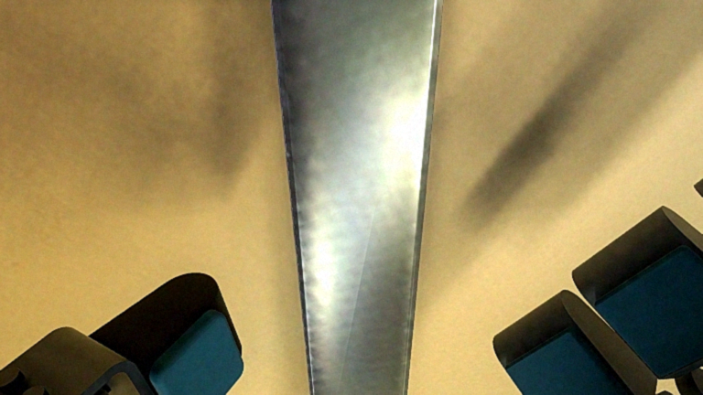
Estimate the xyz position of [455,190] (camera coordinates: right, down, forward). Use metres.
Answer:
(0.033, -0.002, 0.139)

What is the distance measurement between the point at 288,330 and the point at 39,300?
8.9 cm

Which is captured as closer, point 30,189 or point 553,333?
point 553,333

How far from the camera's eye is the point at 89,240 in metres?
0.142

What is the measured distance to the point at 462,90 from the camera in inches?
4.79

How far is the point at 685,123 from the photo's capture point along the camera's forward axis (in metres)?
0.131

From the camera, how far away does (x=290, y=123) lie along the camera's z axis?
0.095m

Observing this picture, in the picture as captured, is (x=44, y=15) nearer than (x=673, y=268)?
No

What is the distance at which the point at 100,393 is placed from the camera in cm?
7.6

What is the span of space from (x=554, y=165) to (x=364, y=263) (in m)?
0.069

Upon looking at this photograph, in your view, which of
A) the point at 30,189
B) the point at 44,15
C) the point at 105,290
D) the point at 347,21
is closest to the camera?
the point at 347,21

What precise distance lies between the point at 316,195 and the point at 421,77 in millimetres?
37

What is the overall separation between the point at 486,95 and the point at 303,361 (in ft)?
0.416

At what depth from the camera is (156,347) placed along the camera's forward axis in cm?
8.4

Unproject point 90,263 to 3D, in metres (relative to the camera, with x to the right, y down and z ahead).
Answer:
(-0.089, 0.023, 0.147)

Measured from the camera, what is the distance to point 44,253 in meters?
0.144

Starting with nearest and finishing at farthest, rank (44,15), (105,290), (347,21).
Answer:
1. (347,21)
2. (44,15)
3. (105,290)

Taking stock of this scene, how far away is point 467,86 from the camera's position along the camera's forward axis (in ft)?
0.398

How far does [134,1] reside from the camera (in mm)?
105

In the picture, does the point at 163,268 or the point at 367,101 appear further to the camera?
the point at 163,268

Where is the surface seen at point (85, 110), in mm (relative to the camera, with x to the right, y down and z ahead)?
(-73, -24, 119)

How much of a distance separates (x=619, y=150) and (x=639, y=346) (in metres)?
0.067

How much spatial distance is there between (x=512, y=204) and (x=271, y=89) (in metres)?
0.085
